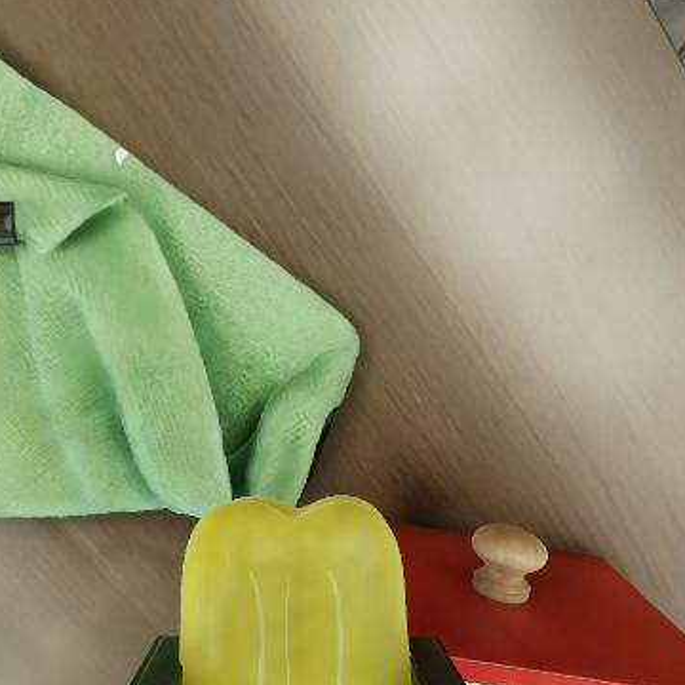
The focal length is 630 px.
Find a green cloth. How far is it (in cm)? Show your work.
Position in the image: (6, 244)
Edges: (21, 76), (21, 515)
Size in the image = 515 - 76 = 439 px
Real size: about 16.0 cm
Distance from the camera = focal length * real size / size in the image = 630 * 16.0 / 439 = 23.0 cm
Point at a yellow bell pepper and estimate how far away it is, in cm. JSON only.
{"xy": [311, 617], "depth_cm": 9.6}
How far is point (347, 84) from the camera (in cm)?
21.9
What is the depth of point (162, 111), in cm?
22.3
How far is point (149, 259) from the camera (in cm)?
22.1
